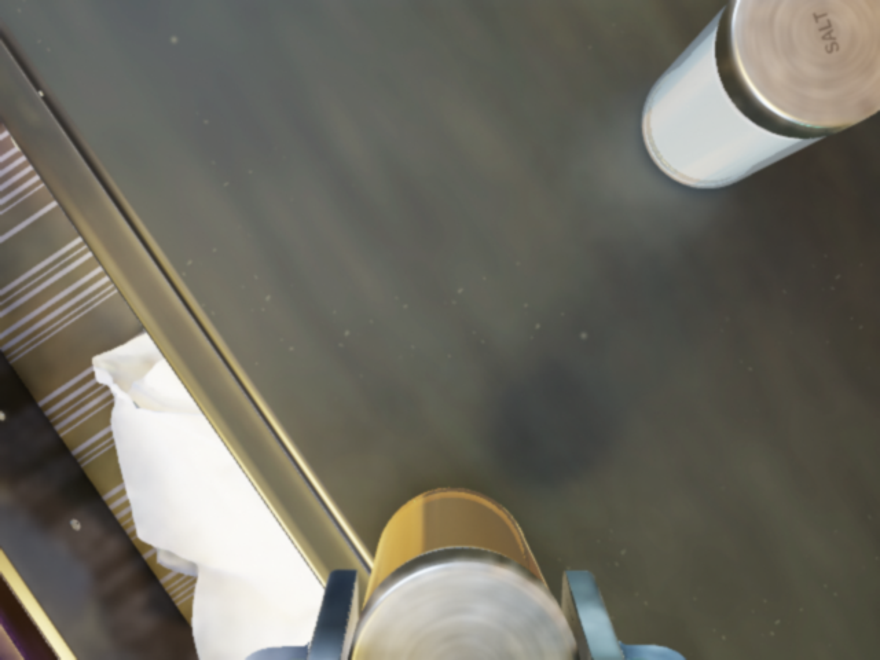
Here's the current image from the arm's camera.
| fingertip distance (the glass jar at 677,142) (centimeters) | 15.1 |
